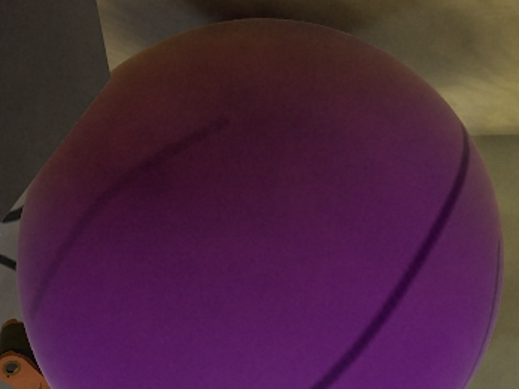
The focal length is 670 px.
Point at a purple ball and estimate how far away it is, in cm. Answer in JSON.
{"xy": [228, 233], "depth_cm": 12.8}
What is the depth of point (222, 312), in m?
0.127
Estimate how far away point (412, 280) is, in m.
0.138
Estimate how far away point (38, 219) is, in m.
0.147
